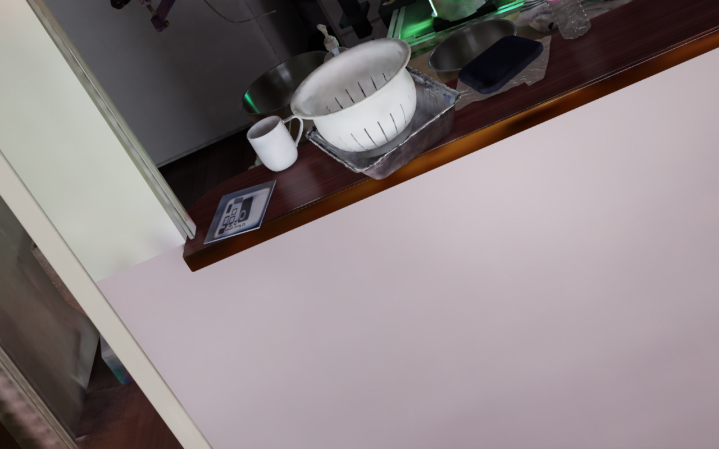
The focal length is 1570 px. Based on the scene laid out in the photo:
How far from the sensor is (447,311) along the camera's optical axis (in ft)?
11.13

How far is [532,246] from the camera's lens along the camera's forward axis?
3.31 m

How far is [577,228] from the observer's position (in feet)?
10.77

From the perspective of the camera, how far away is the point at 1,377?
4.79 metres

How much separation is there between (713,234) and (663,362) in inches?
13.38

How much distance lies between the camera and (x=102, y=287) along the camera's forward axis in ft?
11.02

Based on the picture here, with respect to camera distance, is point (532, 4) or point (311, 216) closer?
point (311, 216)

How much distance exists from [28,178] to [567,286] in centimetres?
115.4

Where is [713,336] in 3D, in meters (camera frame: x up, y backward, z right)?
(-0.245, -3.429, 0.773)

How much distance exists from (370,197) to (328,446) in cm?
66.9

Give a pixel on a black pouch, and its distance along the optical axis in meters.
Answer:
(494,67), 3.221 meters

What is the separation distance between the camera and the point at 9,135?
3164 mm

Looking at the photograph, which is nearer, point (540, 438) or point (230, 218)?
point (230, 218)

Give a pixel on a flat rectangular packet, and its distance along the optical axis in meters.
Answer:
(240, 219), 3.257 meters

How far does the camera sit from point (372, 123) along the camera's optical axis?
3094mm

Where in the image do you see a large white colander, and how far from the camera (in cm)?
(355, 133), 310.5 cm

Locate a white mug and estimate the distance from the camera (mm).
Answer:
(277, 142), 3310 mm

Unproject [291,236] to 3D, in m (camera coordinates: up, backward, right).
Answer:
(-0.024, -3.291, -0.143)

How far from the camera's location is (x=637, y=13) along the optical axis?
3168mm

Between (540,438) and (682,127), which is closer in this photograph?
(682,127)

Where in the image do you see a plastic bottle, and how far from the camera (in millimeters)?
(565, 14), 3167 millimeters

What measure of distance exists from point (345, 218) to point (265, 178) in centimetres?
21.3
